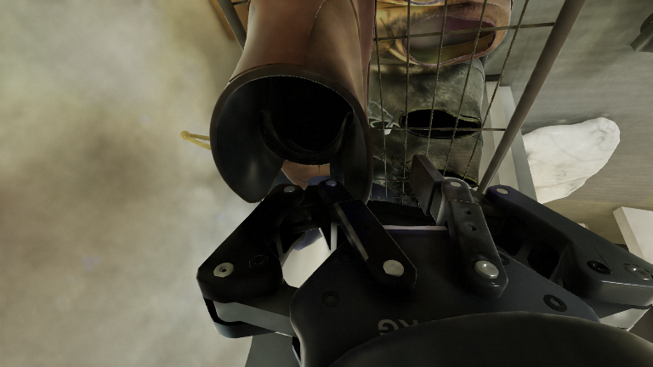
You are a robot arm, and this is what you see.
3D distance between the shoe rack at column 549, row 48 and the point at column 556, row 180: 95.6 cm.
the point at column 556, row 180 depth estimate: 91.8 cm.
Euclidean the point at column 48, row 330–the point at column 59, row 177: 19.5 cm.
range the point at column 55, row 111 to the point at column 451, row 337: 47.0 cm.
